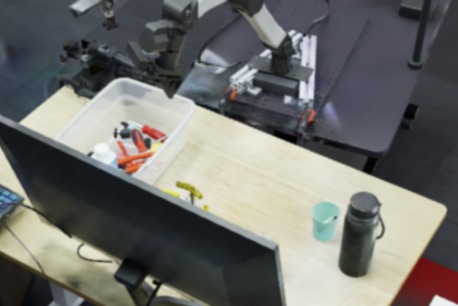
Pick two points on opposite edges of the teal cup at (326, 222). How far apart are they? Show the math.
Physical size ≈ 10.0 cm
Opposite edges: (326, 202), (326, 240)
Size in the image = 240 − 202 = 38 px
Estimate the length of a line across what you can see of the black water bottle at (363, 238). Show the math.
Physical size ≈ 8.1 cm
Opposite edges: (342, 236), (375, 240)
Size in the image = √((375 − 342)² + (240 − 236)²) = 33 px
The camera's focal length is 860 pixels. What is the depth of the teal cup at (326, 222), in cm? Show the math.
Depth = focal length × physical size / size in the image = 860 × 10.0 / 38 = 226.3 cm
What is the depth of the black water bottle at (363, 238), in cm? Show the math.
Depth = focal length × physical size / size in the image = 860 × 8.1 / 33 = 211.1 cm
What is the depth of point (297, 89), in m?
2.676
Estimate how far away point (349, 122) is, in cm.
260.4
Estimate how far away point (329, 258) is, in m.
2.205
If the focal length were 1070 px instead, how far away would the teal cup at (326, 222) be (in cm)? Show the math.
Depth = focal length × physical size / size in the image = 1070 × 10.0 / 38 = 281.6 cm
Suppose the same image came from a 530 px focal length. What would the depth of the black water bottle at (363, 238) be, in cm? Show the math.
Depth = focal length × physical size / size in the image = 530 × 8.1 / 33 = 130.1 cm
